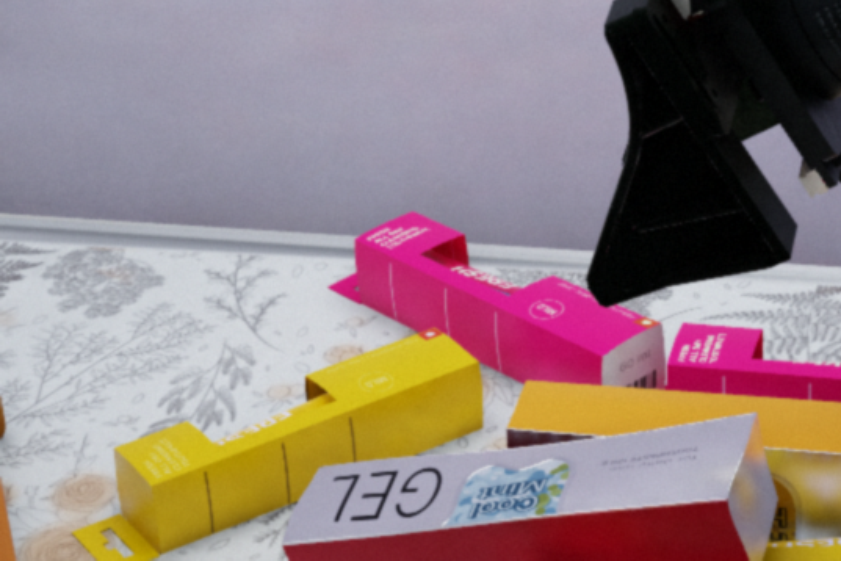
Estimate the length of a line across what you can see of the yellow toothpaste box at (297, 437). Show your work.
Physical size ≈ 15.9 cm
Endpoints: (120, 508), (479, 366)
Apparent size = sqrt((479 - 120)^2 + (508 - 366)^2) = 386 px
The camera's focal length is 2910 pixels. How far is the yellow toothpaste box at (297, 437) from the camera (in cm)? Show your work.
Distance from the camera = focal length * physical size / apparent size = 2910 * 15.9 / 386 = 119.9 cm
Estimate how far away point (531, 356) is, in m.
1.235
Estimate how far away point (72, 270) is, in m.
1.364
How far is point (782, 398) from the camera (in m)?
1.139
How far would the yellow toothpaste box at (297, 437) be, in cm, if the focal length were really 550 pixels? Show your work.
Distance from the camera = focal length * physical size / apparent size = 550 * 15.9 / 386 = 22.7 cm
